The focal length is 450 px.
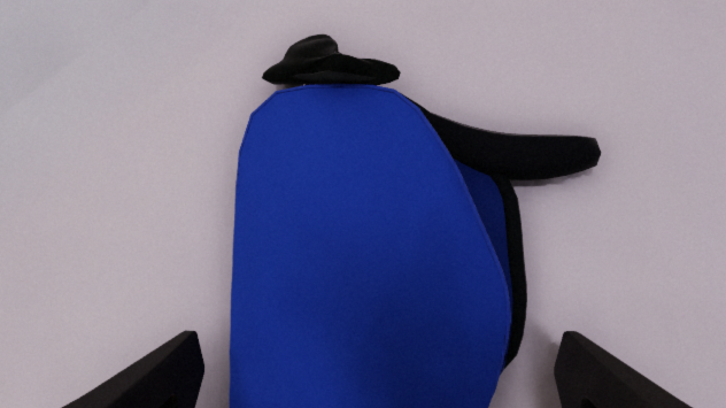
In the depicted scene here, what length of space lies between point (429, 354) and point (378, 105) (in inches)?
2.73

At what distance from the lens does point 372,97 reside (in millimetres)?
131

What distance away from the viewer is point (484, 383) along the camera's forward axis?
12.1 cm

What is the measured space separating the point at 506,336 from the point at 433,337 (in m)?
0.02

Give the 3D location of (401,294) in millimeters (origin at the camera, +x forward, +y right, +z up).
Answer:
(114, 10, -23)

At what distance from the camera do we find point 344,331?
112 mm

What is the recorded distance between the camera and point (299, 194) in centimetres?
12.1

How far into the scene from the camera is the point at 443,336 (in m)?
0.12

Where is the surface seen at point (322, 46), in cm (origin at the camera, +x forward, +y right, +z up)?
(13.9, -1.3, 4.9)

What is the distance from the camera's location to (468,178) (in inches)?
5.61

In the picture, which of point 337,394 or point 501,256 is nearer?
point 337,394

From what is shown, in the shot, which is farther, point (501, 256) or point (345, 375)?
point (501, 256)

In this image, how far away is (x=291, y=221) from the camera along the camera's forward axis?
12.0 centimetres

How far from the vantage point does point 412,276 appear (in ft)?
0.38

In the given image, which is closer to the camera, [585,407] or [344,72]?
[585,407]

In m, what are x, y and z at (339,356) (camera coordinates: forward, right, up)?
(0.112, -0.006, -0.038)

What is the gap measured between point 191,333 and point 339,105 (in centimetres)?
7.3

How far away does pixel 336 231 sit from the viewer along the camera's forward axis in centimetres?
11.7

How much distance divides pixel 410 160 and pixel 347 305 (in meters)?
0.04

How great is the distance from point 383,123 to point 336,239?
3.6cm

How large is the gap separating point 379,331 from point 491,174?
6.4 cm
